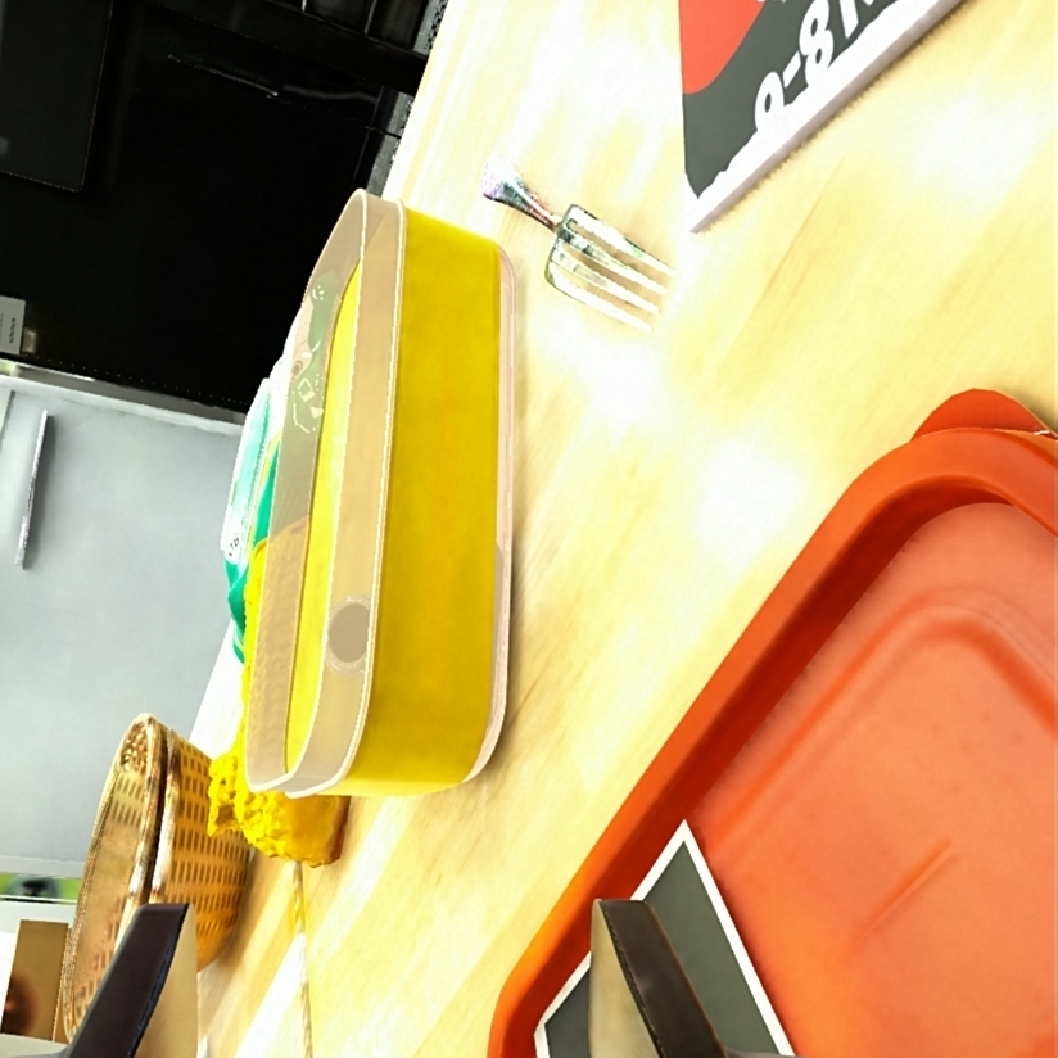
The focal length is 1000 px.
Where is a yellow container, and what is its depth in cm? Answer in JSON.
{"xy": [430, 482], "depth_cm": 35.1}
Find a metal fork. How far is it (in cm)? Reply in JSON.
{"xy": [501, 176], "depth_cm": 44.9}
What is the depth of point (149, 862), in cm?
61.5
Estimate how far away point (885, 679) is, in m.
0.19
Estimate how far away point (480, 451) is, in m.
0.36
